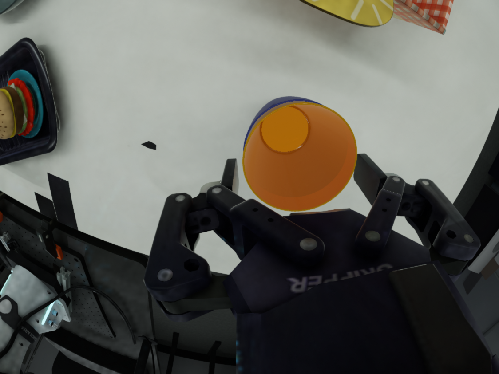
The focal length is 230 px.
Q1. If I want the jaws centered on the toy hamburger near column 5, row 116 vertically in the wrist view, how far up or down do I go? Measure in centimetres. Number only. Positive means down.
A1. -5.1

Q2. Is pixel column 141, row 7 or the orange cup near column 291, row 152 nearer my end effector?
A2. orange cup near column 291, row 152

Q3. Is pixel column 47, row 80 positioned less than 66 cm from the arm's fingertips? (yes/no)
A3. Yes.

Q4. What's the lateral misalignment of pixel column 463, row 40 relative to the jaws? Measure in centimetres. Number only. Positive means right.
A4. +23.7

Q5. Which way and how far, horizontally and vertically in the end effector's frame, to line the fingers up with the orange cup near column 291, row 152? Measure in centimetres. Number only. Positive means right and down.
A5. [+0.7, +1.8]

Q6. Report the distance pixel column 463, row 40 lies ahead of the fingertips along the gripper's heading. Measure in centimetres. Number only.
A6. 7.5

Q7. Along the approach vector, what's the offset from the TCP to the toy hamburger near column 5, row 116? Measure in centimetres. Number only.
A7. 1.4

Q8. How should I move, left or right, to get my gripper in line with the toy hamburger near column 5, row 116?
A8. left

